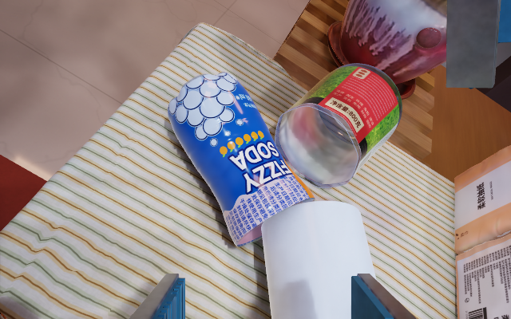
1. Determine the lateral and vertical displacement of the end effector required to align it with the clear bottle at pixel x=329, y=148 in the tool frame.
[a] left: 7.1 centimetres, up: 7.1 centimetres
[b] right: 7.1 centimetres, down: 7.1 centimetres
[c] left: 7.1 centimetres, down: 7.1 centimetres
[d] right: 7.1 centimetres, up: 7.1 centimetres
d
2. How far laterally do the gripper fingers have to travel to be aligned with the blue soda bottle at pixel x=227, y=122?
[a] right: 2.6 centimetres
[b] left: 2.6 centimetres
b
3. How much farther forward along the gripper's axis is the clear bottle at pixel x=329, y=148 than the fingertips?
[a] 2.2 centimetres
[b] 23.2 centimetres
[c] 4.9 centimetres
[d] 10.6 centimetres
b
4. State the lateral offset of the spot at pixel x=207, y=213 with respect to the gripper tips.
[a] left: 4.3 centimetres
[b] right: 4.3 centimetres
a
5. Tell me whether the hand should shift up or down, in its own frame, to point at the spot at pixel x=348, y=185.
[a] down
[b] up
b
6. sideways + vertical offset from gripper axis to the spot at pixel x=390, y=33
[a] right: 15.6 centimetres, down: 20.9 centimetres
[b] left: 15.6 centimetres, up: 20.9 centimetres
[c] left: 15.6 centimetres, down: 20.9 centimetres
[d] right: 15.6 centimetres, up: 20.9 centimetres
d
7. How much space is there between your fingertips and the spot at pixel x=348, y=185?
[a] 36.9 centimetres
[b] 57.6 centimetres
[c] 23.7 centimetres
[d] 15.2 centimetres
c
